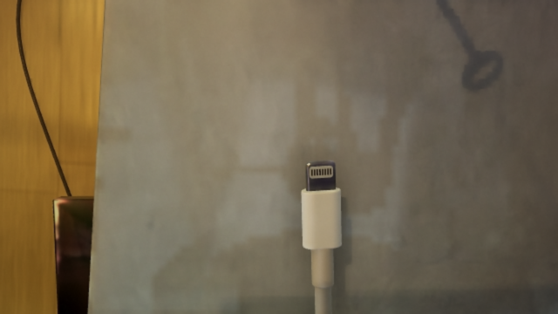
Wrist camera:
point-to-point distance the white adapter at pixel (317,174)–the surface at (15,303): 100.1 cm.
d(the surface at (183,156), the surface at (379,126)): 5.7 cm.
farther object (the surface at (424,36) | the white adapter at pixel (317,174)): The surface at (424,36).
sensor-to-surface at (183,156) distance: 15.2 cm.
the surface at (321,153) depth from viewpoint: 15.1 cm.
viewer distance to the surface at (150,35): 14.9 cm.
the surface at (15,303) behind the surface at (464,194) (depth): 80.0 cm.
